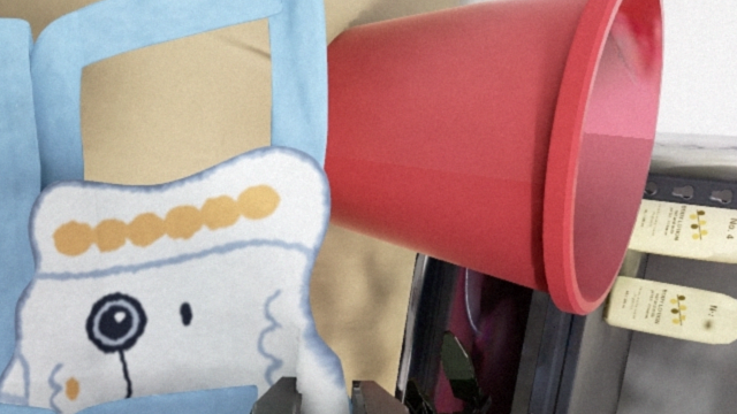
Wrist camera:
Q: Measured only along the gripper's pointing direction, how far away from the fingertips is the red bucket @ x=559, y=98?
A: 40.2 centimetres
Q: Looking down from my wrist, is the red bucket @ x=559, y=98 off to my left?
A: nope
